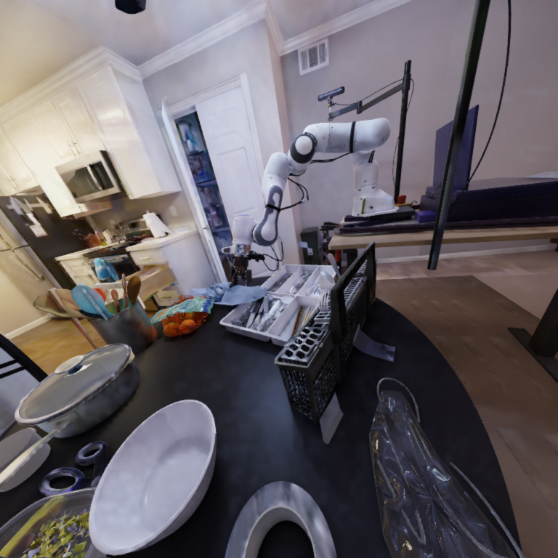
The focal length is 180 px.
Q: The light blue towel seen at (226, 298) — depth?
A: 72 cm.
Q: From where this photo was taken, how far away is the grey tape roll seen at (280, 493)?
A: 24 cm.
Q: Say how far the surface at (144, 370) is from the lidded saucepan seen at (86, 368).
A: 13 cm.
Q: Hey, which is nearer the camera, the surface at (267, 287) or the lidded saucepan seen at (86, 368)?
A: The lidded saucepan seen at (86, 368).
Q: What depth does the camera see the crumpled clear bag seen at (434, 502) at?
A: 22 cm.
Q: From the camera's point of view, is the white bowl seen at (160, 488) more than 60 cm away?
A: No.
